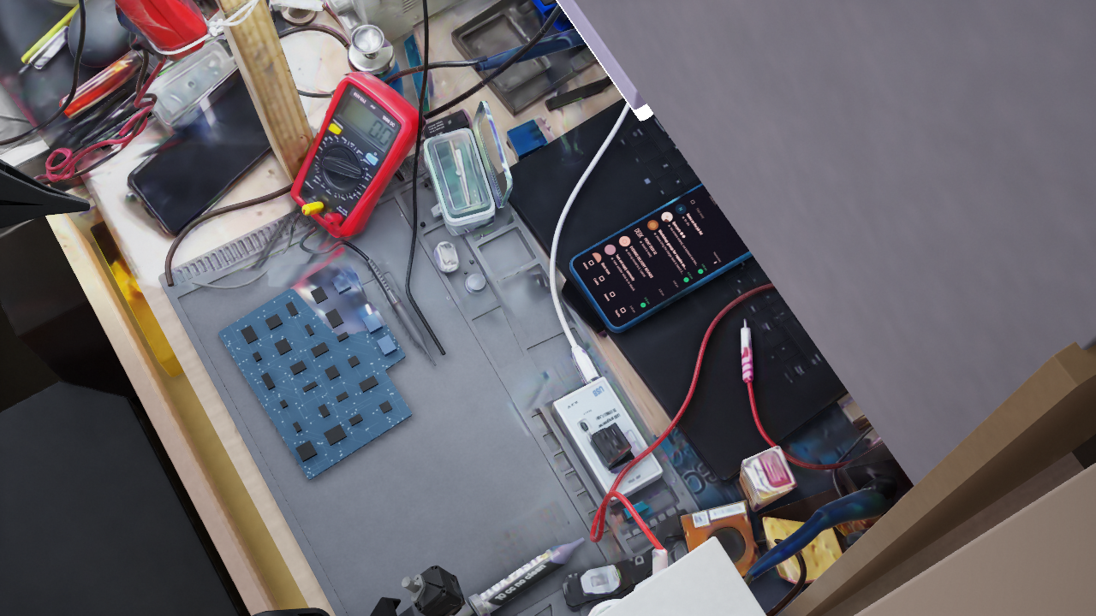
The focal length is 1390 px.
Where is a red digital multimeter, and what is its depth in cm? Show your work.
Pixel: (329, 189)
Edges: (312, 217), (392, 87)
Apparent span = √((392 − 312)² + (217 − 87)²) = 153 px
Physical span ≈ 13.1 cm
Depth = focal length × physical span ÷ apparent span = 1390 × 13.1 ÷ 153 = 119.0 cm
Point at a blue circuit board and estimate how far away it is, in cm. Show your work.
Pixel: (309, 369)
Edges: (280, 294), (372, 441)
Apparent span = √((372 − 280)² + (441 − 294)²) = 173 px
Physical span ≈ 15.5 cm
Depth = focal length × physical span ÷ apparent span = 1390 × 15.5 ÷ 173 = 124.5 cm
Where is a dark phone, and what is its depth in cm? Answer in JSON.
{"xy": [187, 173], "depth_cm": 124.6}
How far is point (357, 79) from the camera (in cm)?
116.2
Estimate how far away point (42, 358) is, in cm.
171.4
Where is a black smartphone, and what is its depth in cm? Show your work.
Pixel: (624, 273)
Edges: (636, 220), (681, 296)
Apparent span = √((681 − 636)² + (296 − 220)²) = 88 px
Physical span ≈ 7.9 cm
Depth = focal length × physical span ÷ apparent span = 1390 × 7.9 ÷ 88 = 124.8 cm
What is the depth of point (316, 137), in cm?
119.2
